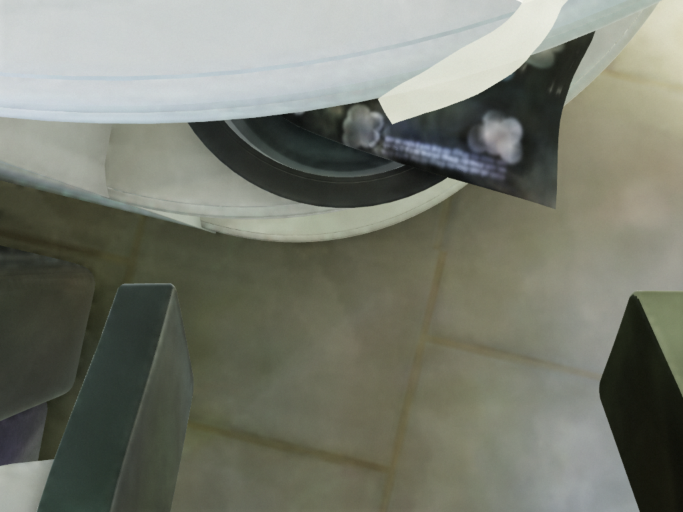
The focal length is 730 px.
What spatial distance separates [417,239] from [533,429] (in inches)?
9.04

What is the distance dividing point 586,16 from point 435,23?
0.104 feet

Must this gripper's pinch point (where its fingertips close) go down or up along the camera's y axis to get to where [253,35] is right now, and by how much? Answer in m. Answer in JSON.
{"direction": "up", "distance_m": 0.052}

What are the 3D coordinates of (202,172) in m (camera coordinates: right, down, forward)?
(-0.078, -0.047, 0.410)

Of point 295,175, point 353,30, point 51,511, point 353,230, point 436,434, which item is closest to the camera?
point 51,511

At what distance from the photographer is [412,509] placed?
75.3cm

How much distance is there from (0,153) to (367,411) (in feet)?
1.761

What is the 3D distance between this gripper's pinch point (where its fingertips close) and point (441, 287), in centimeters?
66.2

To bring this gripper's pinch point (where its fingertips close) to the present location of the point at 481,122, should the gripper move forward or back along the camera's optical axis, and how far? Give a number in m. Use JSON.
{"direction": "forward", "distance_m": 0.210}

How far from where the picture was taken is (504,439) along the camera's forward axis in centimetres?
75.5

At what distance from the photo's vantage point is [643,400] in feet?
0.300

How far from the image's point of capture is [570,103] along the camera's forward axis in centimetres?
76.5

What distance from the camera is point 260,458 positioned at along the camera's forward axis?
755 mm

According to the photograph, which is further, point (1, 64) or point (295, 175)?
point (295, 175)

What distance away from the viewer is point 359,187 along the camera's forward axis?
354 mm

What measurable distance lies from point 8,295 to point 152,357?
1.736 ft

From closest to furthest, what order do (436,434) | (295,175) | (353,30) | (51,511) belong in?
(51,511)
(353,30)
(295,175)
(436,434)

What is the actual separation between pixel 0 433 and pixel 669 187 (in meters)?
0.696

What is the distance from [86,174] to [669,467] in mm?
347

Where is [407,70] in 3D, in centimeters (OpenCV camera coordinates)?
(1.4, -3.8, 15.0)

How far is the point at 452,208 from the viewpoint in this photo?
0.762 meters

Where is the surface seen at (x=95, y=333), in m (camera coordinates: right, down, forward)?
(-0.255, 0.080, 0.760)

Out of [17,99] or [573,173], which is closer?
[17,99]

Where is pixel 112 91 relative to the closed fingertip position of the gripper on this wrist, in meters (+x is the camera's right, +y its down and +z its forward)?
(-0.055, -0.041, 0.044)

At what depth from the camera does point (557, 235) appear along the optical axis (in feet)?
2.497

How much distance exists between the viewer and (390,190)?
1.161 feet

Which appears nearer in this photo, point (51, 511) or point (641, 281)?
point (51, 511)
